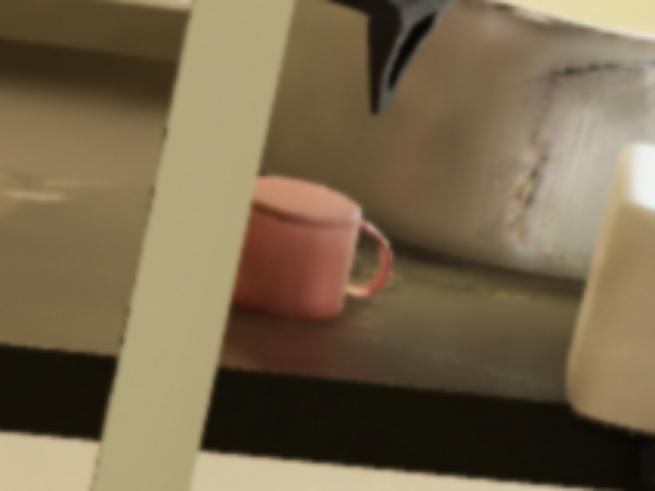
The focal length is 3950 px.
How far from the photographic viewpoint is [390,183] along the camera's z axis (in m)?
2.485

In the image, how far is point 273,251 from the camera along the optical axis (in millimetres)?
2302

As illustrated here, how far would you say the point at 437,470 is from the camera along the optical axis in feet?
7.435

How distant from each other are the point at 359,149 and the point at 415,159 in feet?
0.130

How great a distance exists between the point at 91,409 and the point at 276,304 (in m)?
0.164

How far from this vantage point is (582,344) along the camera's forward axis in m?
2.272

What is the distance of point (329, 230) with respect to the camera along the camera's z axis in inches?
90.69

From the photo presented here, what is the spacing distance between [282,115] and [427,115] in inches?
4.70

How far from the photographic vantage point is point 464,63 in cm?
245.0

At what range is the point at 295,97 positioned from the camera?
2.531 m

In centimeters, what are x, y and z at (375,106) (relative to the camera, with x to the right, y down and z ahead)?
(2.7, -7.9, 225.4)

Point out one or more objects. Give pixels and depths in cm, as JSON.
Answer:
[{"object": "pink mug", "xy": [291, 251], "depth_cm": 230.1}]

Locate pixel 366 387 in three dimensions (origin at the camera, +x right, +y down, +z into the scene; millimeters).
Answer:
(22, 80, 2236)

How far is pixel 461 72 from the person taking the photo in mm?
2452
